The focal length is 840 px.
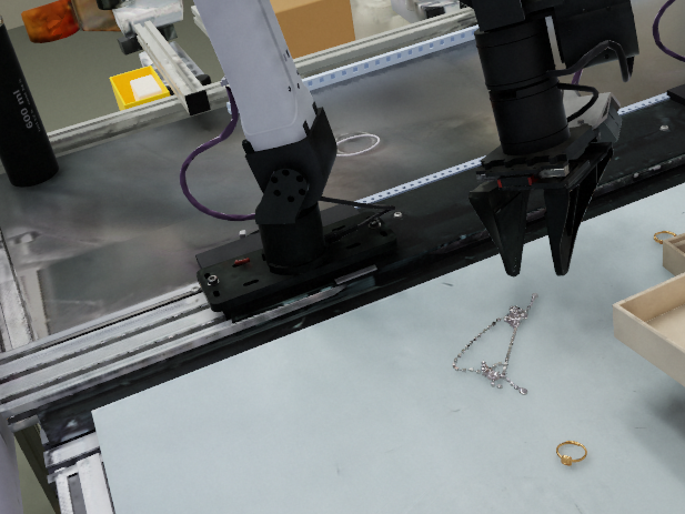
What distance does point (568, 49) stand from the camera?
25.48 inches

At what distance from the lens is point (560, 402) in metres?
0.660

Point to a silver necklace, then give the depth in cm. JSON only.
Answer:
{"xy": [515, 312], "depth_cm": 74.7}

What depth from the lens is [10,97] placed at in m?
1.043

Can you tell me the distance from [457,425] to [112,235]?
19.79 inches

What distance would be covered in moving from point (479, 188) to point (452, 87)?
48.2cm

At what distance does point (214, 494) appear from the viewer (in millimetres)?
635

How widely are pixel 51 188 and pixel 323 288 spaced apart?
0.468 meters

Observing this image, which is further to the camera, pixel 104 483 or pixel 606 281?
pixel 606 281

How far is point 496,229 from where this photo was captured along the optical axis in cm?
71.1

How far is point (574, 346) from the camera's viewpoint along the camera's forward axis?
70.8 cm

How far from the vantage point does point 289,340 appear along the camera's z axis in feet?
2.528

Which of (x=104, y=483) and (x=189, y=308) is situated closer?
(x=104, y=483)

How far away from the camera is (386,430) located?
66.3cm

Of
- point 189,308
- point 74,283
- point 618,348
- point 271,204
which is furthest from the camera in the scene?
point 74,283

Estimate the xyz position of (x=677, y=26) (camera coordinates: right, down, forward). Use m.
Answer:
(0.486, -0.335, 1.223)

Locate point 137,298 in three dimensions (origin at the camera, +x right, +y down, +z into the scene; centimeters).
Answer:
(-21.1, 4.2, 86.3)

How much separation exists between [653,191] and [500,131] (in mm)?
299
